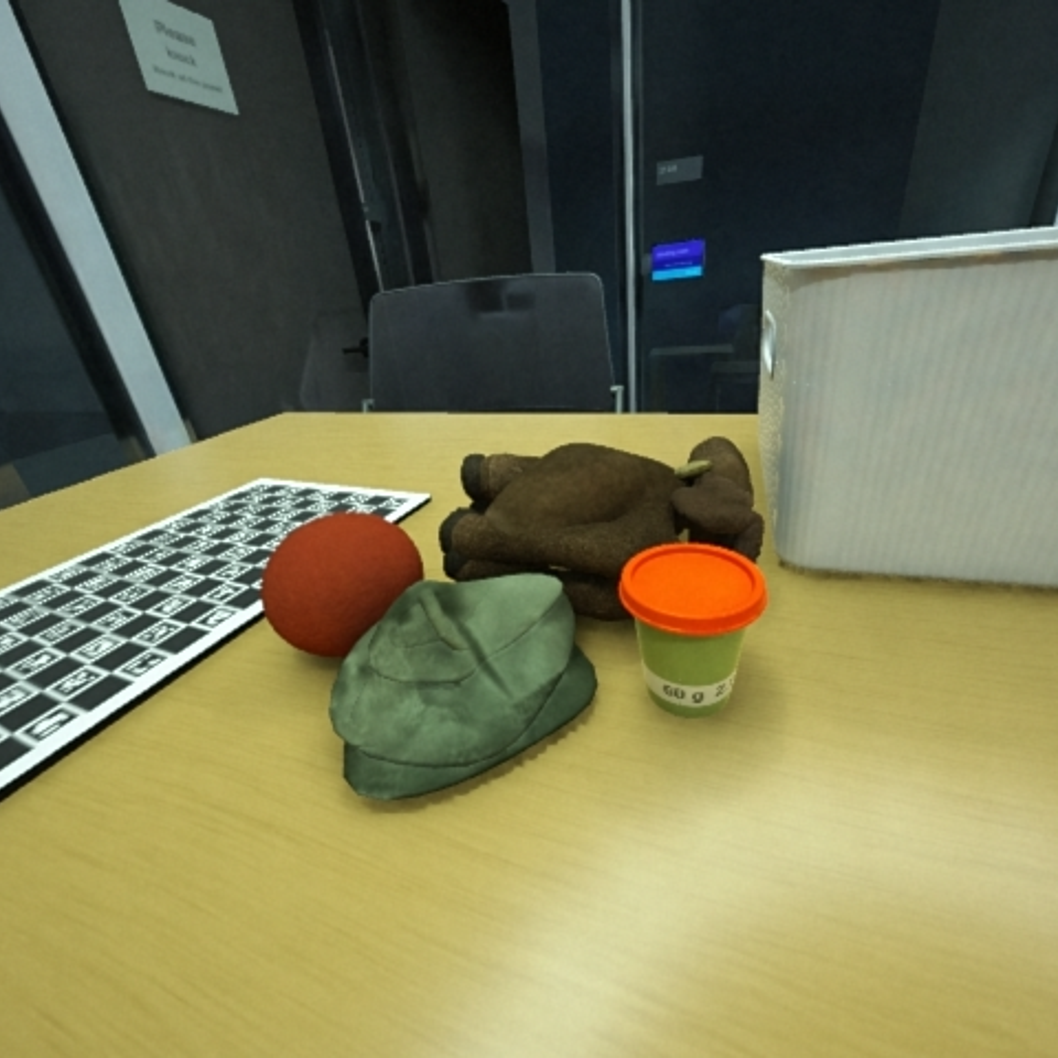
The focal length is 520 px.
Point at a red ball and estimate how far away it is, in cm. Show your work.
Position in the image: (342, 589)
Opposite edges: (278, 634), (391, 522)
Apparent size = sqrt((391 - 278)**2 + (634 - 522)**2) = 159 px
Real size ~ 7.4 cm
Distance = focal length * real size / apparent size = 520 * 7.4 / 159 = 24.2 cm
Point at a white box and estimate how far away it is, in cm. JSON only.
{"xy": [911, 366], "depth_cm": 23.2}
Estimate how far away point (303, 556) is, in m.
0.240
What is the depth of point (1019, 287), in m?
0.207
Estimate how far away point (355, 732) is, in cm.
20.4
